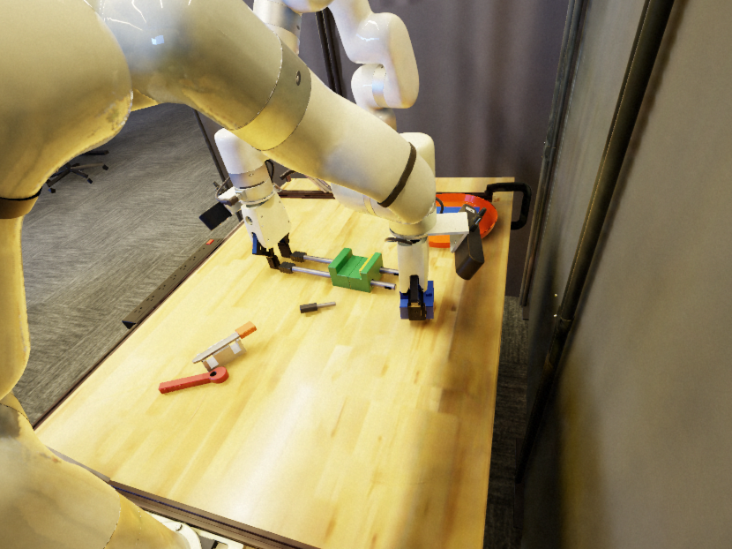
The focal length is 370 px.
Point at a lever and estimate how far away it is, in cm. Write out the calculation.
Position in the image: (222, 372)
Edges: (159, 391), (228, 373)
Apparent span = sqrt((228 - 159)^2 + (391 - 373)^2) = 71 px
True span: about 12.5 cm
Depth = focal length * true span / apparent span = 370 * 12.5 / 71 = 65.1 cm
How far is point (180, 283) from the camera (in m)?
0.952
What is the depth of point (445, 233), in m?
0.585
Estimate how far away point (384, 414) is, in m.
0.594
